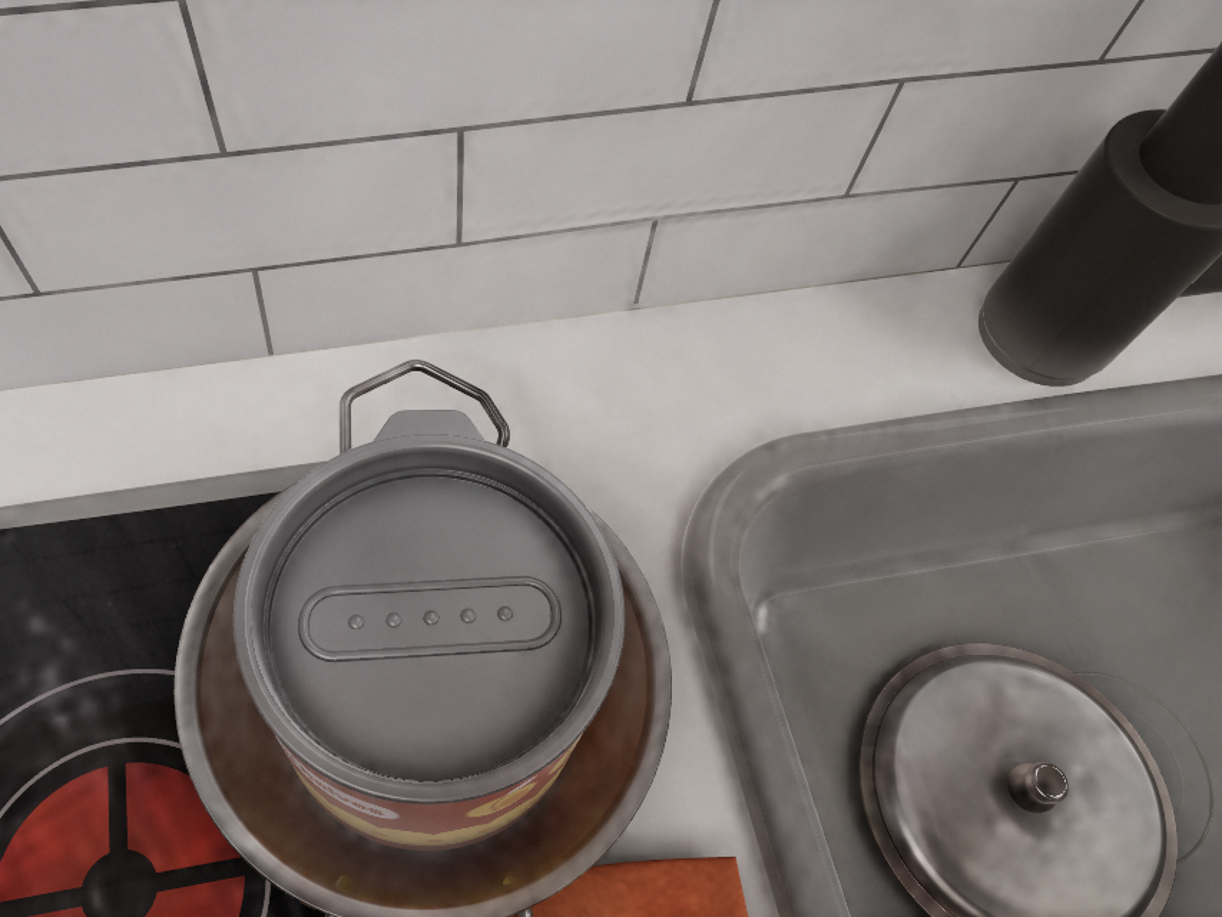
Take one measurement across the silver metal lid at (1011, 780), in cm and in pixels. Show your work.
Real size ~ 8.8 cm
Endpoints: (859, 780), (1164, 780)
Apparent size = 1164 - 859 = 305 px
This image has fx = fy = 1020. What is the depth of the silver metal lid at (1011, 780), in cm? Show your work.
Depth = focal length * real size / apparent size = 1020 * 8.8 / 305 = 29.4 cm
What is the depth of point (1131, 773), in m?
0.284
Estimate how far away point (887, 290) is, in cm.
29.4
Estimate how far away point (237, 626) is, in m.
0.167
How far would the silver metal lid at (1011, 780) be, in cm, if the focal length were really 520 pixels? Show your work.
Depth = focal length * real size / apparent size = 520 * 8.8 / 305 = 15.0 cm
